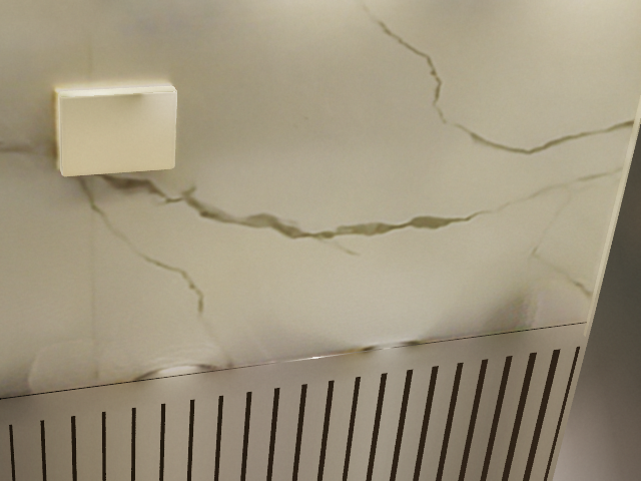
Operator: Estimate, in the real 3D scene, the distance from point x=73, y=117 to point x=151, y=90. Tell me briefly.
Robot: Point x=73, y=117 and point x=151, y=90 are 0.08 meters apart.
Operator: Checking: how far is point x=153, y=104 from my camera right now? Tell me briefly.
Robot: Looking through the camera, point x=153, y=104 is about 1.22 meters away.
Operator: What is the true 3D distance from point x=126, y=131 to point x=138, y=114? Tell me briefly.
Robot: distance from point x=126, y=131 to point x=138, y=114 is roughly 0.02 meters
Operator: What's the camera's distance to point x=173, y=125? Tell me briefly.
Robot: Point x=173, y=125 is at a depth of 1.24 meters.
Operator: How far does point x=138, y=114 lie from the point of view of this shot? Tell me briefly.
Robot: In camera coordinates, point x=138, y=114 has a depth of 1.22 meters.
